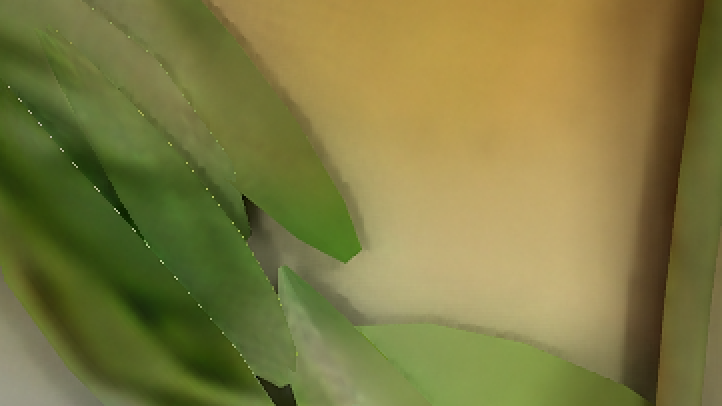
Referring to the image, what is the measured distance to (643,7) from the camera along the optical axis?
0.408 feet

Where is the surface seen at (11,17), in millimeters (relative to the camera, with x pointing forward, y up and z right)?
(130, 22, -41)

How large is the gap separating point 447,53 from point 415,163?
1.5 centimetres

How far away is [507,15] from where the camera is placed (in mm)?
127

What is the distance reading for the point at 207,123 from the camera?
0.429 feet

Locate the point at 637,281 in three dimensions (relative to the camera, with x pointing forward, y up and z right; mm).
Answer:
(130, -10, 37)

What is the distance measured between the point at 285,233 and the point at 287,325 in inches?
0.50

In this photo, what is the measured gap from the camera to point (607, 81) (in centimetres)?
12.6

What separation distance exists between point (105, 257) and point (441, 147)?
4.4 cm

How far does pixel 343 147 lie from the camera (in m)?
0.133

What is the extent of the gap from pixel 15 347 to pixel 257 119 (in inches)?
1.86

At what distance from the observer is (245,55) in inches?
5.06

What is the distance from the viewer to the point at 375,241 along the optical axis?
0.440ft

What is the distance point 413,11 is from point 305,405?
0.053m

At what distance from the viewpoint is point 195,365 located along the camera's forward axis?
0.133 meters

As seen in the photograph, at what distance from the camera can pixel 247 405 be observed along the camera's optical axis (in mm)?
133

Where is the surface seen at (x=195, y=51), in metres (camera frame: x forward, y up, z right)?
(0.130, 0.019, -0.020)
